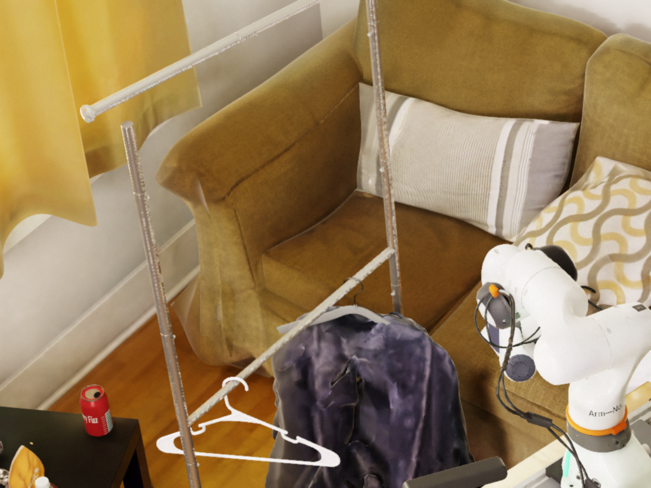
What distance separates the white hanger at pixel (330, 456) from the camera? Measure in cm. Answer in a sentence.
Answer:
Along the camera's viewing axis, the white hanger at pixel (330, 456) is 427 centimeters out.
I'd like the distance from the camera to the spot at (502, 80). Measure in cm. Answer in a sentence.
Answer:
From the viewpoint of this photo, the spot at (502, 80) is 518 centimeters away.
How far are the grey hanger at pixel (338, 312) and the spot at (621, 206) from each other? Measure in cm. Answer in a sentence.
Answer:
The grey hanger at pixel (338, 312) and the spot at (621, 206) sit about 79 centimeters from each other.
What's the depth of the metal clothes rack at pixel (180, 402) in this frame? Measure in cm. Answer in a sentence.
Answer:
Relative to the camera, the metal clothes rack at pixel (180, 402) sits at a depth of 406 centimeters.
